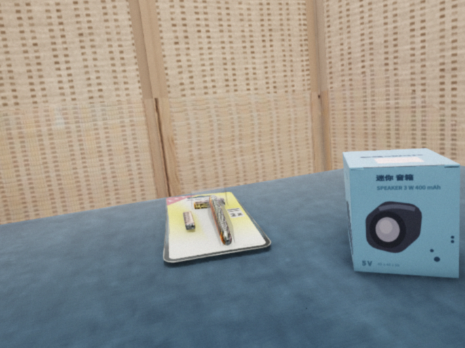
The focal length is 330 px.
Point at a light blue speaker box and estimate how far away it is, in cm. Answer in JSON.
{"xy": [397, 203], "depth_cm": 24.3}
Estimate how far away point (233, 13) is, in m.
0.89
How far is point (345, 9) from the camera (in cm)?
91.9
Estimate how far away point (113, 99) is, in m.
0.81
